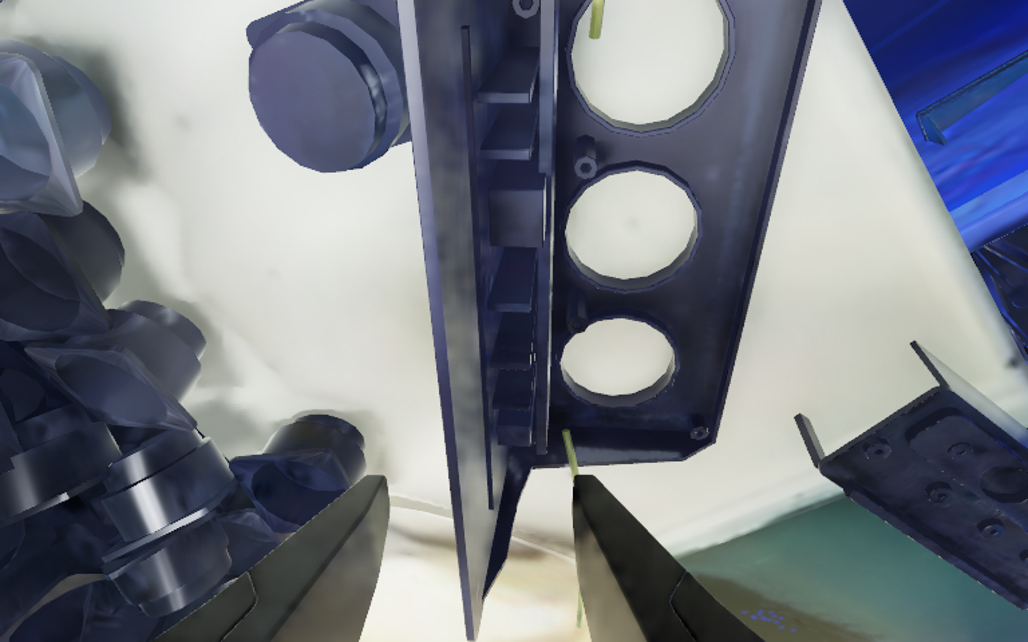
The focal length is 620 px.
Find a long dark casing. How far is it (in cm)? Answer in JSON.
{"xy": [933, 470], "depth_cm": 20.4}
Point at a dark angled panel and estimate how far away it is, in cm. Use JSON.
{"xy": [501, 83], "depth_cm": 13.2}
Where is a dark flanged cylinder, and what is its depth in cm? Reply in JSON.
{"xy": [125, 392], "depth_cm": 22.9}
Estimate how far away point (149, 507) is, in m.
0.21
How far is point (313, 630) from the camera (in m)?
0.09
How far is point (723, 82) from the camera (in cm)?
16.0
